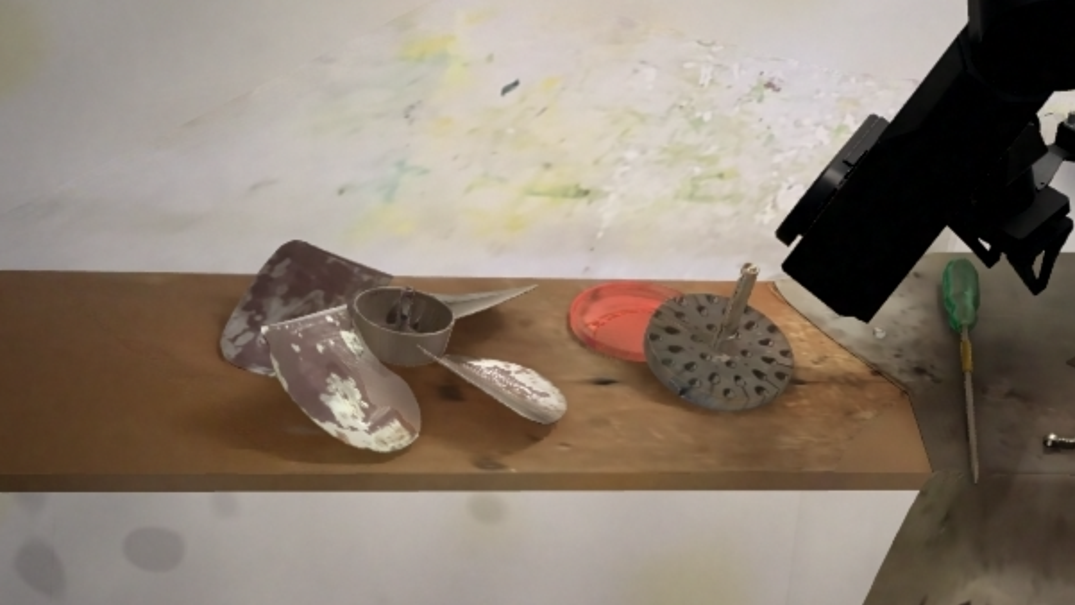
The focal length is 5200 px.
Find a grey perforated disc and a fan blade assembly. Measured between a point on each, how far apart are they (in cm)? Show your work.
Grey perforated disc: at (744, 353), depth ≈ 454.4 cm
Fan blade assembly: at (351, 317), depth ≈ 444.8 cm
Offset across the image ≈ 33.9 cm
Depth offset = 454.4 - 444.8 = 9.6 cm
Straight-line distance = √(offset across the image² + depth offset²) = √(33.9² + 9.6²) = 35.2 cm
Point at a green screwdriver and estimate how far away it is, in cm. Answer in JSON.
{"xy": [964, 310], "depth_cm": 464.2}
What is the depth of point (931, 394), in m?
4.56
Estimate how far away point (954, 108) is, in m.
3.97
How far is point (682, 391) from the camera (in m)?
4.49
